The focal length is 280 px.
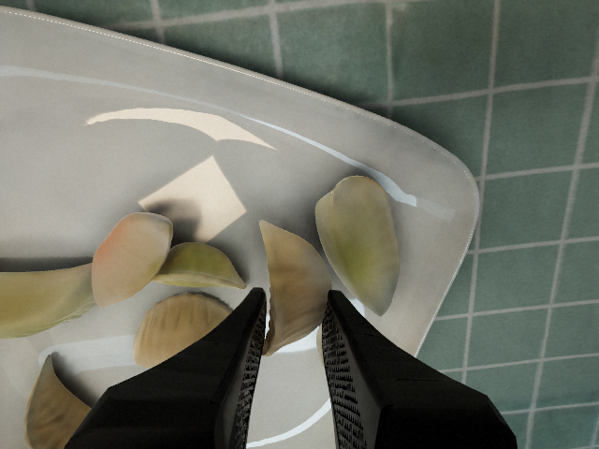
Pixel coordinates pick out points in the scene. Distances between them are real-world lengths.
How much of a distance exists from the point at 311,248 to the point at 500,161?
0.105 m

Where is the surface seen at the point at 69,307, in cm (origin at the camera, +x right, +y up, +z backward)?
(-10.1, -3.6, -12.5)

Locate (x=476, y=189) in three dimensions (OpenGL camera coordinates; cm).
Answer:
(7.0, 1.4, -11.2)

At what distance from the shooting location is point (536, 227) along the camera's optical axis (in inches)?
5.89

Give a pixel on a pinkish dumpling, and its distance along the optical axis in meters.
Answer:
(137, 248), 0.116 meters

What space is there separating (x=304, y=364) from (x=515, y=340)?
12.7cm

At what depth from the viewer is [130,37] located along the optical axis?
0.100 metres

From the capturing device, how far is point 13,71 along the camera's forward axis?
108 millimetres

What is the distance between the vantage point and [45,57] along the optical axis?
0.106m

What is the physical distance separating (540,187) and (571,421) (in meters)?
0.169

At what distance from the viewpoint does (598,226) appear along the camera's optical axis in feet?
0.494

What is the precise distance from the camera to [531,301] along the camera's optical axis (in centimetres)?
16.3

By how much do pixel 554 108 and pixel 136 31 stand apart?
18.8 cm

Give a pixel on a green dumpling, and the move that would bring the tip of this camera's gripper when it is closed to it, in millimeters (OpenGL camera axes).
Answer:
[356, 250], offset (25, 24, 0)

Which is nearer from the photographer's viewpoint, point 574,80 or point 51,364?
point 574,80

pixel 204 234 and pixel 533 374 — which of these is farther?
pixel 533 374

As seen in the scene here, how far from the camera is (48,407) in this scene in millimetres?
144

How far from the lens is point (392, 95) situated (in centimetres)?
12.6

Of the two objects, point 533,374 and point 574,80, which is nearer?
point 574,80
